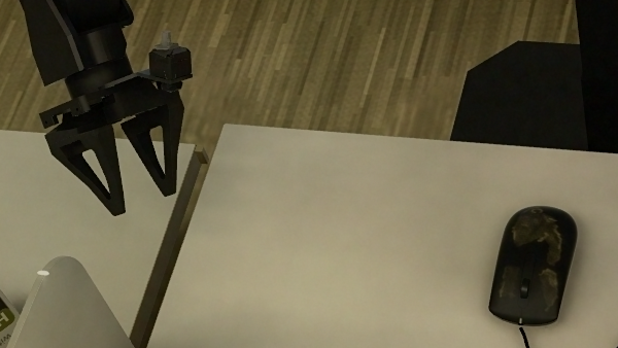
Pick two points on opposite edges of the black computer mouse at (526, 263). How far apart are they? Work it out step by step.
Real size ≈ 6.0 cm
Opposite edges: (497, 256), (569, 274)
Size in the image = √((569 - 497)² + (274 - 256)²) = 74 px
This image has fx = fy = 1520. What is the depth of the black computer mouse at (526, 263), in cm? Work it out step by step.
Distance from the camera = focal length × real size / size in the image = 1520 × 6.0 / 74 = 123.2 cm
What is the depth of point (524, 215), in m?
1.26
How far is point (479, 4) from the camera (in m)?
2.55
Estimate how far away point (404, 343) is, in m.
1.25
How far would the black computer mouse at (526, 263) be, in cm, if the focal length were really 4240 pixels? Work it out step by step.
Distance from the camera = focal length × real size / size in the image = 4240 × 6.0 / 74 = 343.8 cm
